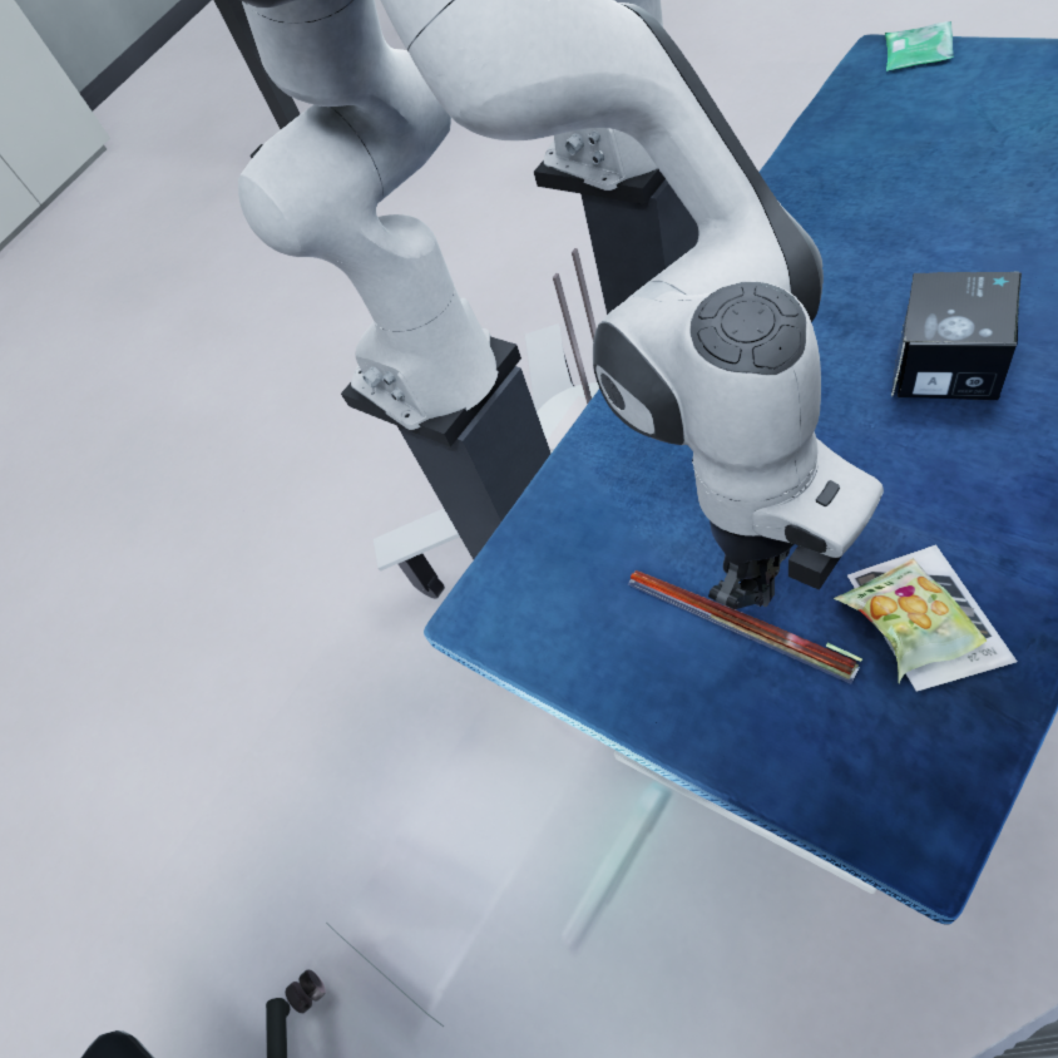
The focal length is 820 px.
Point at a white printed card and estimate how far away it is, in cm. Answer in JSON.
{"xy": [998, 653], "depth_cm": 75.1}
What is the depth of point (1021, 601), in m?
0.771
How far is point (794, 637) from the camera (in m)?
0.811
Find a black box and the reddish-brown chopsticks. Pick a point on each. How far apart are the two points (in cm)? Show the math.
Black box: at (968, 334), depth ≈ 83.6 cm
Reddish-brown chopsticks: at (848, 668), depth ≈ 78.0 cm
Difference in the image plane ≈ 36.9 cm
Depth difference = 83.6 - 78.0 = 5.6 cm
Distance = √(difference in the image plane² + depth difference²) = √(36.9² + 5.6²) = 37.3 cm
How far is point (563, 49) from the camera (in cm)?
49.1
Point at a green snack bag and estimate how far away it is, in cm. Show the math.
Location: (915, 626)
Edges: (877, 576), (942, 660)
Apparent size = √((942 - 877)² + (660 - 576)²) = 106 px
Physical size ≈ 10.4 cm
Depth = focal length × physical size / apparent size = 820 × 10.4 / 106 = 80.5 cm
